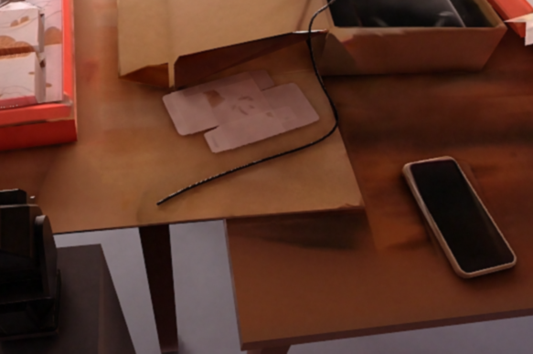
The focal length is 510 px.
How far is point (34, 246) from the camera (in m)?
0.441
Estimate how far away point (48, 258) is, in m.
0.460
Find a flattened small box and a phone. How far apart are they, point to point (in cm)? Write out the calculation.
Flattened small box: pixel (243, 115), depth ~ 72.0 cm
Phone: pixel (453, 230), depth ~ 62.4 cm
Gap in the image plane ~ 29.2 cm
Depth gap = 72.0 - 62.4 = 9.6 cm
Distance = sqrt(gap in the image plane**2 + depth gap**2) = sqrt(29.2**2 + 9.6**2) = 30.7 cm
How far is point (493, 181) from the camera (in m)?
0.685
